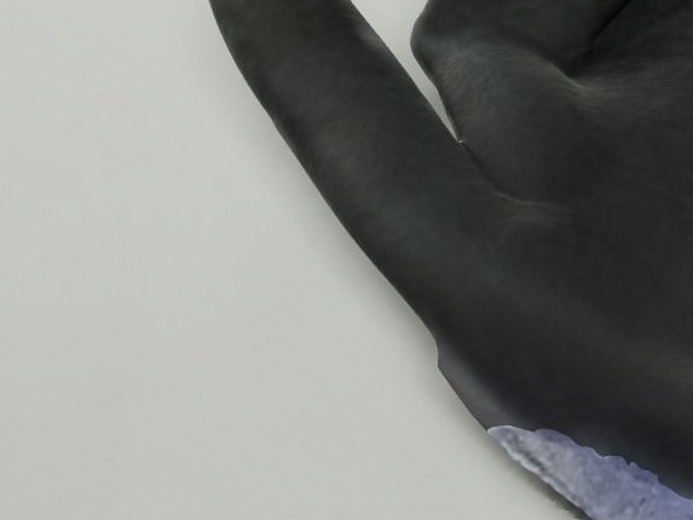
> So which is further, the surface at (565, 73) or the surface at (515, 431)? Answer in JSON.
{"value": "surface at (565, 73)"}
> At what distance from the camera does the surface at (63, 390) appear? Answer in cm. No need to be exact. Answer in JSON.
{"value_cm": 30}
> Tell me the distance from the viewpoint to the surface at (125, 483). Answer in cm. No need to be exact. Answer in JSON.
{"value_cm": 28}
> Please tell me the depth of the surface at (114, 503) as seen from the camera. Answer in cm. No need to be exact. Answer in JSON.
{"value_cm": 28}
